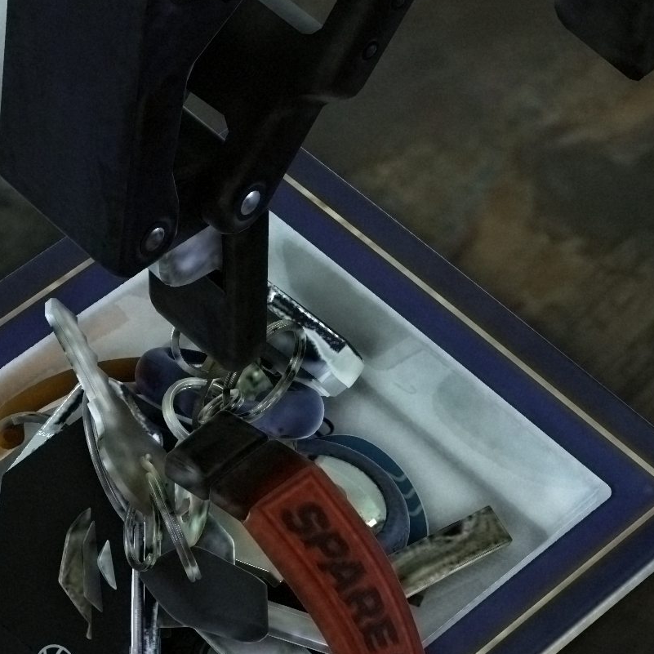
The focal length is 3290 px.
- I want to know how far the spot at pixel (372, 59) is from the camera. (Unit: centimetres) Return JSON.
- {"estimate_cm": 47.4}
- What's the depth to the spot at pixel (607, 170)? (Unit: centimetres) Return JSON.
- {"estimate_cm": 75.4}
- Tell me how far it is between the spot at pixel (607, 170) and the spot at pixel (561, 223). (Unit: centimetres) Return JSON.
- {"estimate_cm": 2.0}
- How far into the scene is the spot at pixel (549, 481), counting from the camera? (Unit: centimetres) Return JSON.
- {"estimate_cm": 67.5}
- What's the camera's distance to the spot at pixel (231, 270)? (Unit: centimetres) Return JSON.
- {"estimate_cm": 49.8}
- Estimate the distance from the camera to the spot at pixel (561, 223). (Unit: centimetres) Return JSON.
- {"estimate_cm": 74.3}
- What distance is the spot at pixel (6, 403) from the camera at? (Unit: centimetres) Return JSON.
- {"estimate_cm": 66.5}
